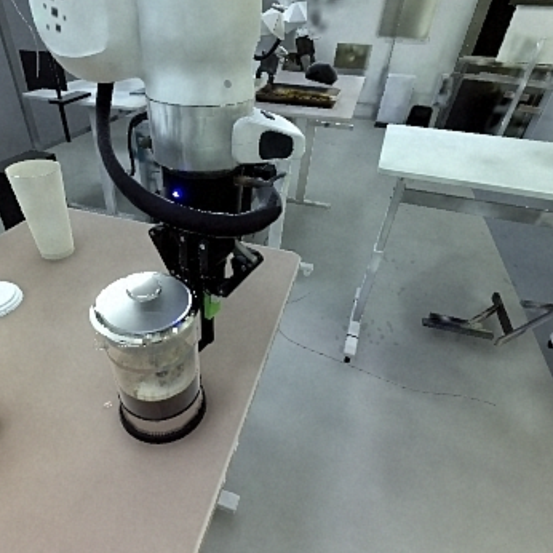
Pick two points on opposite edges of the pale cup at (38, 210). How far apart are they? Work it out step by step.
True size: about 7.6 cm
Edges: (24, 217), (65, 199)
Size in pixels = sqrt((65 - 24)^2 + (217 - 199)^2) = 45 px
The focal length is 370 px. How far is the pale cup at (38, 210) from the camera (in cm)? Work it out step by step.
Distance = focal length * true size / size in pixels = 370 * 7.6 / 45 = 62.5 cm
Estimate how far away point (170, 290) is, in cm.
36.0
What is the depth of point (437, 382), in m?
1.650
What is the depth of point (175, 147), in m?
0.293
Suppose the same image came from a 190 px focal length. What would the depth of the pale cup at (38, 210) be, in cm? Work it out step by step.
Distance = focal length * true size / size in pixels = 190 * 7.6 / 45 = 32.1 cm
